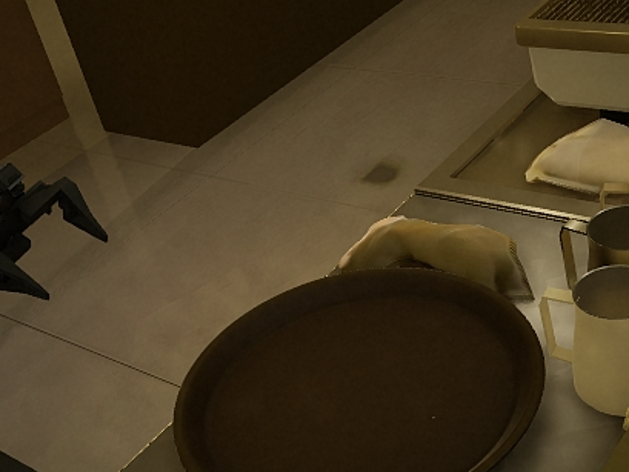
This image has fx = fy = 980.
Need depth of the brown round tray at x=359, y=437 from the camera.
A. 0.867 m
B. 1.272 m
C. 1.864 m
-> A. 0.867 m
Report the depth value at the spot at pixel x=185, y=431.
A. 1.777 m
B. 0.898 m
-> B. 0.898 m
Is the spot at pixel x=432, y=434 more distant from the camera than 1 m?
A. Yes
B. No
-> B. No
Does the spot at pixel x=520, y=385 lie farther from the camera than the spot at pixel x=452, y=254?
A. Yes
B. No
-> B. No
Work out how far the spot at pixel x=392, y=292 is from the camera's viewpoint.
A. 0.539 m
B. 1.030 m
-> B. 1.030 m
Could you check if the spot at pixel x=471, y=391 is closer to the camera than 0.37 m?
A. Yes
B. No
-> B. No
